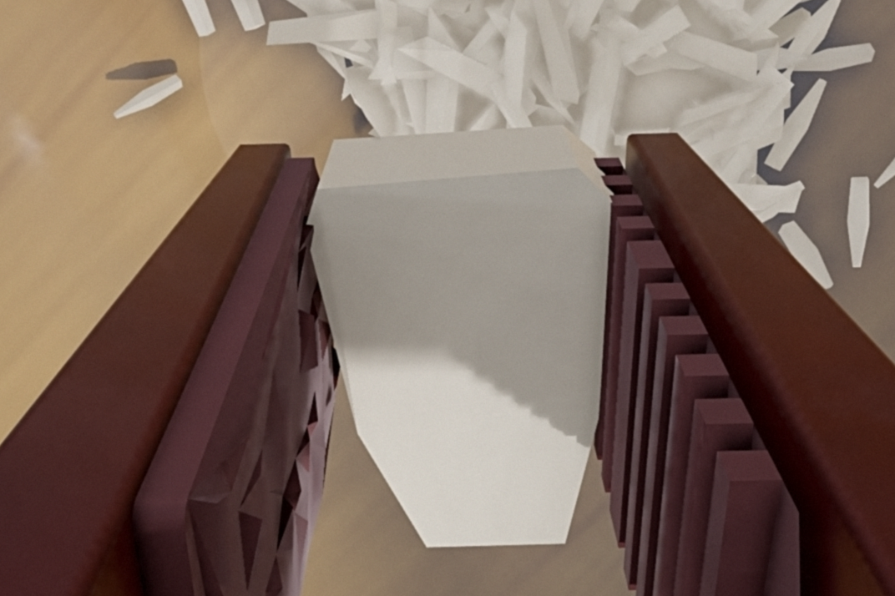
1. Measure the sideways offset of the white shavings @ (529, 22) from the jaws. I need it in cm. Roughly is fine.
right: 1
